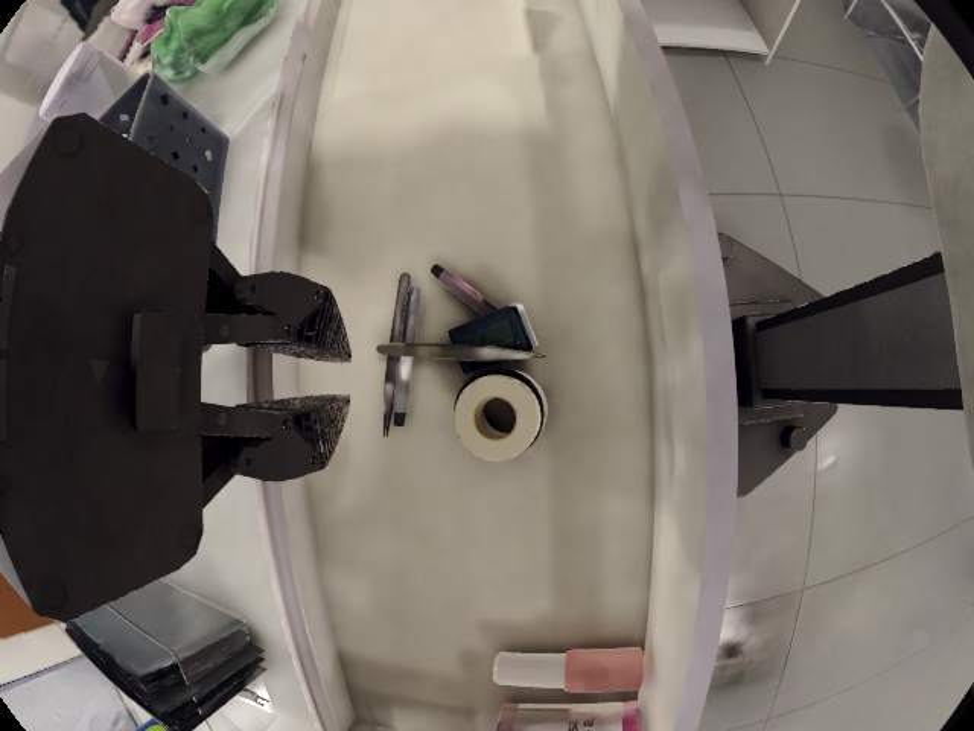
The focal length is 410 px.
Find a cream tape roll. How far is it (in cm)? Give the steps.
Pixel: (506, 448)
Edges: (466, 386), (527, 447)
Apparent span = √((527 − 466)² + (447 − 386)²) = 86 px
Actual span ≈ 4.7 cm
Depth = focal length × actual span / apparent span = 410 × 4.7 / 86 = 22.4 cm
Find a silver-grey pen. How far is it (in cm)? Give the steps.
Pixel: (404, 363)
Edges: (399, 412), (406, 356)
Apparent span = √((406 − 399)² + (412 − 356)²) = 56 px
Actual span ≈ 3.9 cm
Depth = focal length × actual span / apparent span = 410 × 3.9 / 56 = 28.6 cm
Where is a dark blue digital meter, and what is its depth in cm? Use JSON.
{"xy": [513, 322], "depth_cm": 24.2}
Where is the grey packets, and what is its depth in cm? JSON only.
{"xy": [133, 658], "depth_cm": 9.3}
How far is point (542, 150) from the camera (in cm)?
27.4
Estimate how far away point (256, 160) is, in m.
0.166
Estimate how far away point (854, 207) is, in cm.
90.8
